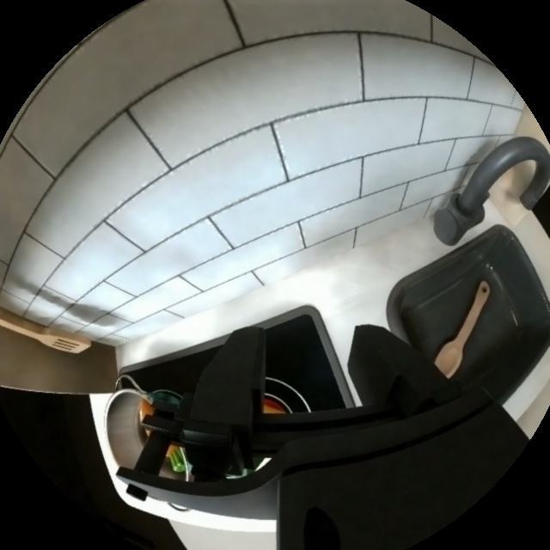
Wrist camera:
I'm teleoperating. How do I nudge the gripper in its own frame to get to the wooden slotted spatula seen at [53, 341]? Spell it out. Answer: two hundred seven millimetres left, thirty-one millimetres down and ten millimetres forward
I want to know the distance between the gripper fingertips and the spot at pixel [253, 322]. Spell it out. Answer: one hundred twenty millimetres
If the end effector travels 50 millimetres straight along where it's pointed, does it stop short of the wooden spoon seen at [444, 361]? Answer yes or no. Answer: yes
